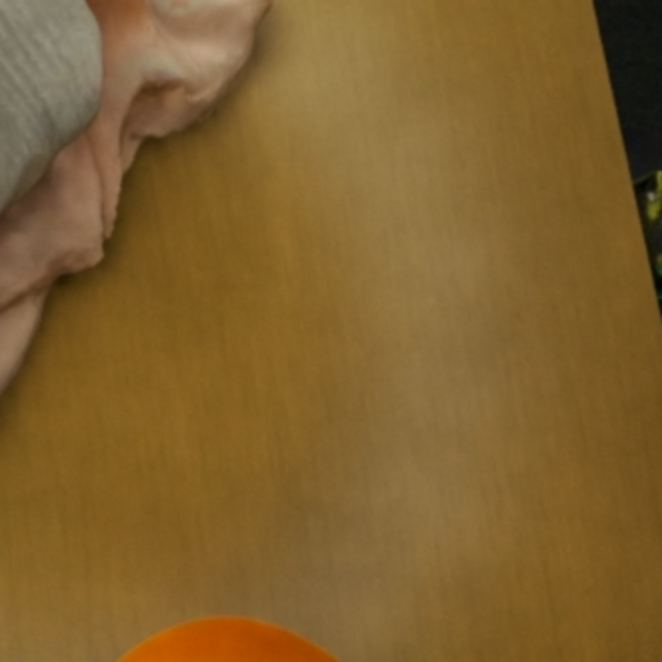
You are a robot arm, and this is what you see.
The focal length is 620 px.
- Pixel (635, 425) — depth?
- about 295 mm
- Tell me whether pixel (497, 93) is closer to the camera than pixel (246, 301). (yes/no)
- no
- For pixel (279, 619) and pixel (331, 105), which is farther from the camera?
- pixel (331, 105)
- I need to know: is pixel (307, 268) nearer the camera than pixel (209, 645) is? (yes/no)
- no
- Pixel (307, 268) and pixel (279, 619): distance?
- about 142 mm
